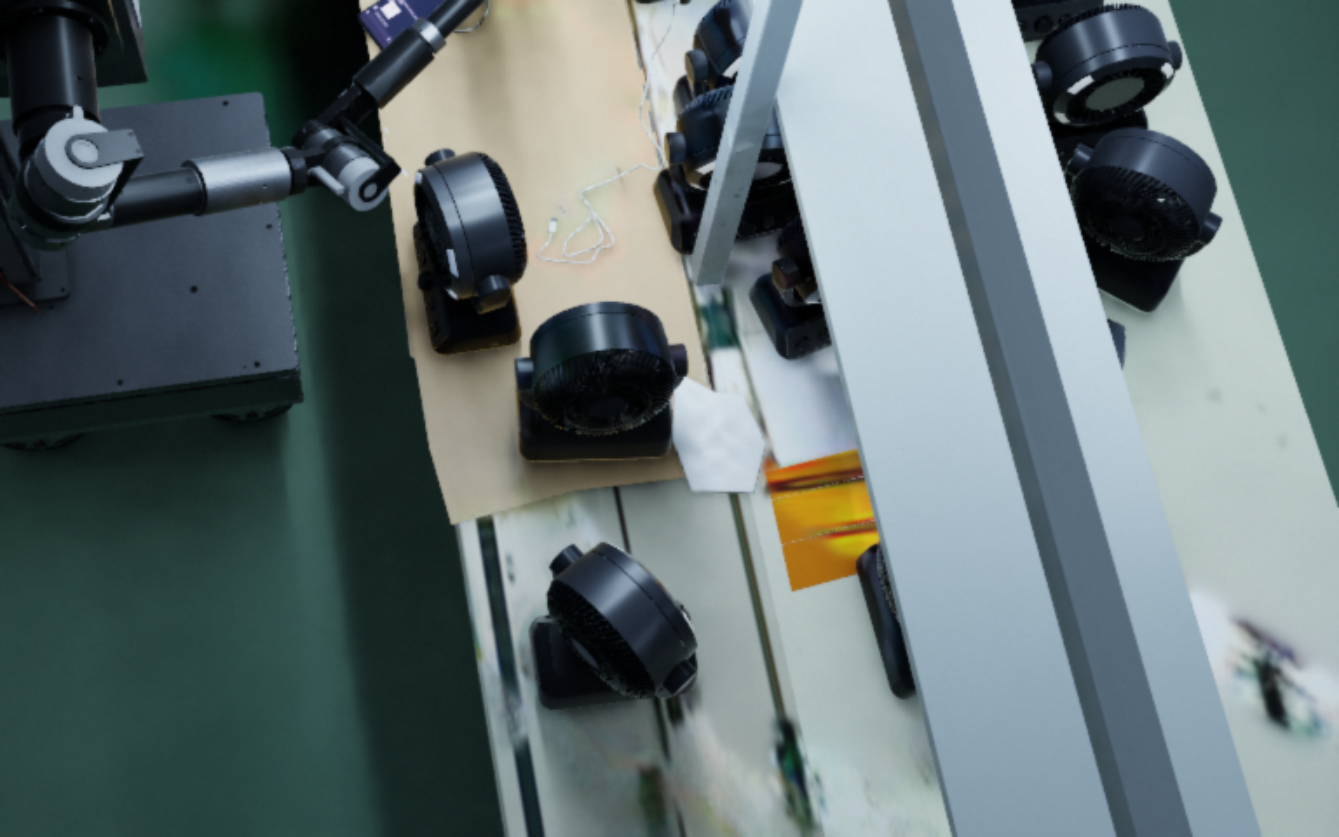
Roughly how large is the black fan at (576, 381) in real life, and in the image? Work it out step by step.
True size ~ 21.5 cm
Endpoints: (516, 383), (683, 378)
Apparent size = sqrt((683 - 516)**2 + (383 - 378)**2) = 167 px
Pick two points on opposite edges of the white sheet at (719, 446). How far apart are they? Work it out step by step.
True size ~ 14.2 cm
Endpoints: (719, 392), (719, 493)
Apparent size = 493 - 392 = 101 px
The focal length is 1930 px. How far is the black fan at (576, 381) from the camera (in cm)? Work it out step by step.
Distance = focal length * true size / apparent size = 1930 * 21.5 / 167 = 248.5 cm
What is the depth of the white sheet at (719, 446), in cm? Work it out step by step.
Distance = focal length * true size / apparent size = 1930 * 14.2 / 101 = 271.3 cm
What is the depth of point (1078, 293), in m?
2.18
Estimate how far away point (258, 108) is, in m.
3.17
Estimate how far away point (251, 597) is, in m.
3.23
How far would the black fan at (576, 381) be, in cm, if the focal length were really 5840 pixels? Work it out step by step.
Distance = focal length * true size / apparent size = 5840 * 21.5 / 167 = 751.9 cm
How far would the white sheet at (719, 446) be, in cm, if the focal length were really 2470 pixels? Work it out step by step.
Distance = focal length * true size / apparent size = 2470 * 14.2 / 101 = 347.3 cm
